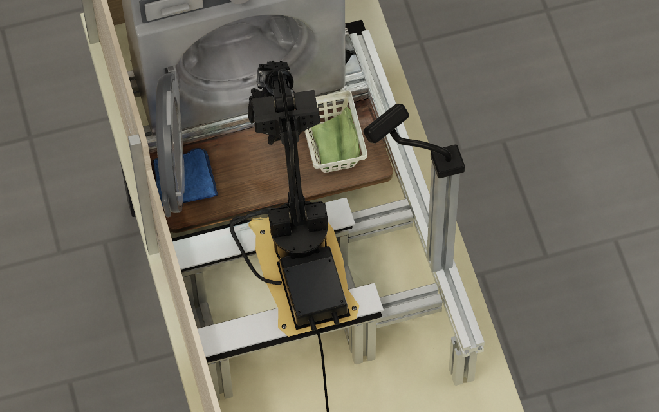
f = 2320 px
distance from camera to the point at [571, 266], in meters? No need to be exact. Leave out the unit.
5.0
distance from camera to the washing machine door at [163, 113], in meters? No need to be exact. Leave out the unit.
3.9
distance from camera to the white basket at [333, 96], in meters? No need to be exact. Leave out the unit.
4.2
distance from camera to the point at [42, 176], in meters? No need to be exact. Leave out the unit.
5.1
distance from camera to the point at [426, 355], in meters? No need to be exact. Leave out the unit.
4.1
